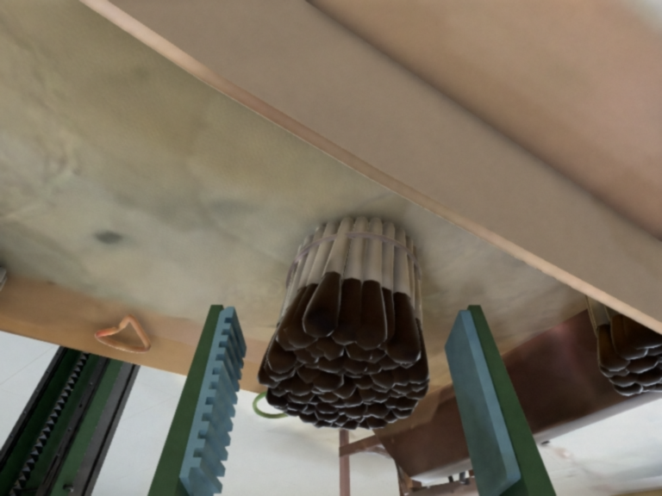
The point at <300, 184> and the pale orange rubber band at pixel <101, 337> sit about 135 millimeters from each other.
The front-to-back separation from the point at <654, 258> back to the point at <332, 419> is 35 millimeters.
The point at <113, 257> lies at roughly 152 millimeters from the camera.
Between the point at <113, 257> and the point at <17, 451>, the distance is 766 millimeters.
